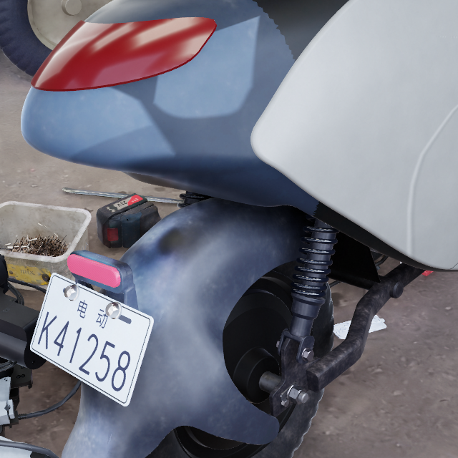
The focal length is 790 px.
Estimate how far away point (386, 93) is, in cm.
83.7
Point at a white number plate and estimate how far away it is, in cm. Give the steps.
Pixel: (79, 320)
Edges: (73, 375), (109, 297)
Size in the image = √((109 − 73)² + (375 − 297)²) = 86 px
Physical size ≈ 9.2 cm
Depth = focal length × physical size / size in the image = 790 × 9.2 / 86 = 84.5 cm
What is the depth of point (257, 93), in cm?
75.6
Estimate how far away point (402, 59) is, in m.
0.852
